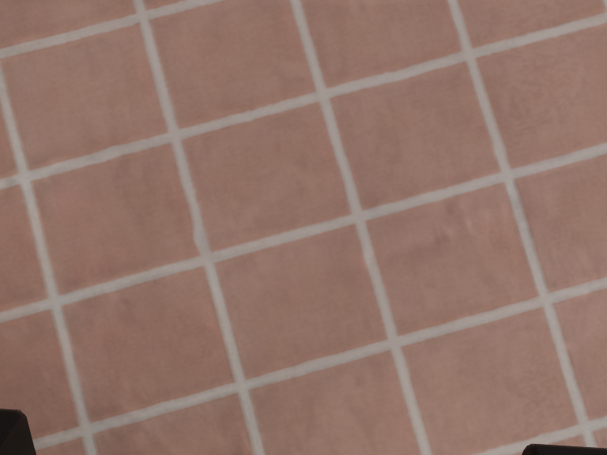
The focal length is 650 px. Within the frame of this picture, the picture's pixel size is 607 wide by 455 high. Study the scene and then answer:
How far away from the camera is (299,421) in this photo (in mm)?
192

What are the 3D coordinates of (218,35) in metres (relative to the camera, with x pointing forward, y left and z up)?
(0.202, 0.027, 0.060)

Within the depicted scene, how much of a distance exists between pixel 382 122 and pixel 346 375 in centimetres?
7.8

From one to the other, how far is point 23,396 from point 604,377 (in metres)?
0.173

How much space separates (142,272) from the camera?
193 mm

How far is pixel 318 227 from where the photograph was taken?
197mm

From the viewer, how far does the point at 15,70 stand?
19.7 centimetres

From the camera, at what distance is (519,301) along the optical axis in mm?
198

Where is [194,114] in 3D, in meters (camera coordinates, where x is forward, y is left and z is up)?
(0.199, 0.034, 0.035)

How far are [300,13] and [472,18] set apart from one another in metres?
0.054

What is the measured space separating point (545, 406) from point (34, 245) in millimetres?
161

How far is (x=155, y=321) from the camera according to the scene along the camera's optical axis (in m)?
0.193

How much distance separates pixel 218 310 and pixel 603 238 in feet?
0.390

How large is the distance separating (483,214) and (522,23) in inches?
2.44

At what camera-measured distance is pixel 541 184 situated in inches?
7.93

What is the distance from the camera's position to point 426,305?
19.7cm

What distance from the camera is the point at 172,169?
197 millimetres

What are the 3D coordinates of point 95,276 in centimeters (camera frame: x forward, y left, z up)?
(19.3, 6.3, -1.5)
